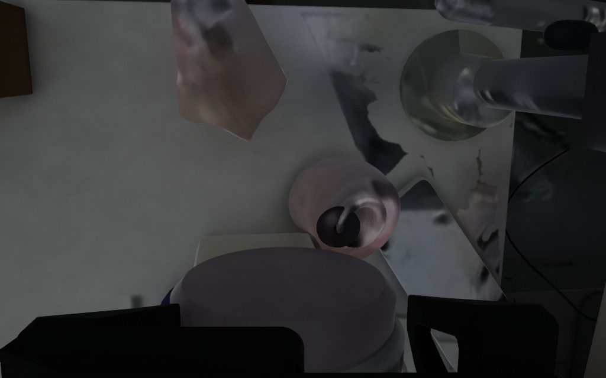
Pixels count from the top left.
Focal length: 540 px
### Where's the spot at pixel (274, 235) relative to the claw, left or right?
left

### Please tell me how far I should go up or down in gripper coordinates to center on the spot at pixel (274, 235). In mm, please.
down by 29

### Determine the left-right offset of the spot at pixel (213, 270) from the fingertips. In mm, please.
left by 37

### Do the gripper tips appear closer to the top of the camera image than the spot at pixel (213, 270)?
no

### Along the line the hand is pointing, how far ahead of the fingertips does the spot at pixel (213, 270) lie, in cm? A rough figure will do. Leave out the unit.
3

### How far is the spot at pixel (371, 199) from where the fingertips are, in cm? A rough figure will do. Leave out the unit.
11

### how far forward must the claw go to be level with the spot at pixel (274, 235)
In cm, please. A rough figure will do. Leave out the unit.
20

